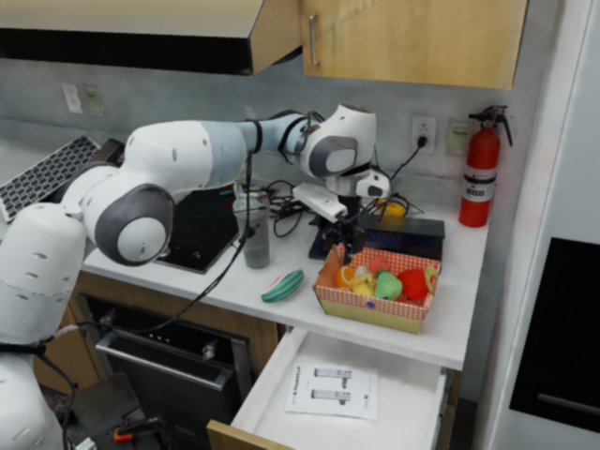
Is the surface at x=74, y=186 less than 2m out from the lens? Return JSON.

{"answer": true}

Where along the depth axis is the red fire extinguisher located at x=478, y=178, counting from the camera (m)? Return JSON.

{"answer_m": 1.38}

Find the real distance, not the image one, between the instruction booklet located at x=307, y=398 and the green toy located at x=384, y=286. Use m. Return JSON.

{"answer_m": 0.33}

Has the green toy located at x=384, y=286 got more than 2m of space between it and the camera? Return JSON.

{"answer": false}

